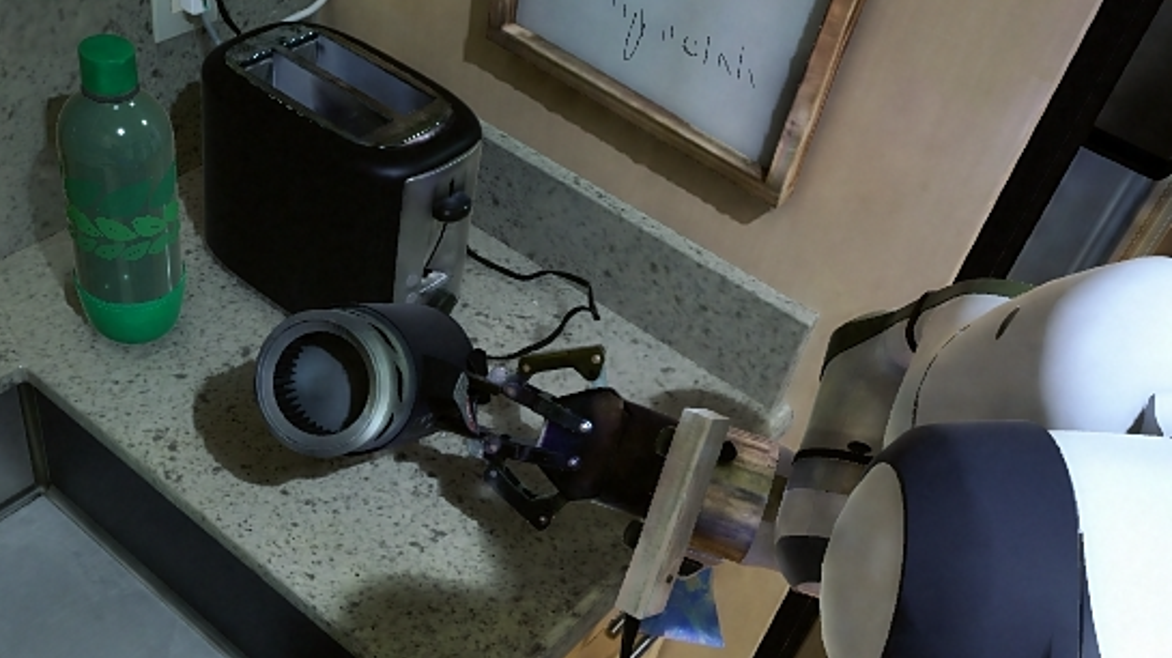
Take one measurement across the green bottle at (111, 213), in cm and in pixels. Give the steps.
Real span ≈ 8.5 cm
Edges: (66, 218), (178, 206)
Span in pixels = √((178 - 66)² + (218 - 206)²) = 113 px
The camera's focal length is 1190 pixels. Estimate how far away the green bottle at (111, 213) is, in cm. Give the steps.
Depth = focal length × real span / span in pixels = 1190 × 8.5 / 113 = 89.5 cm
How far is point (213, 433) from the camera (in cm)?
94.7
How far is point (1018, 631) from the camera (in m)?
0.286
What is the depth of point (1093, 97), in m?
0.832
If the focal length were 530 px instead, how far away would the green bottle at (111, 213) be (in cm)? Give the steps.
Depth = focal length × real span / span in pixels = 530 × 8.5 / 113 = 39.9 cm
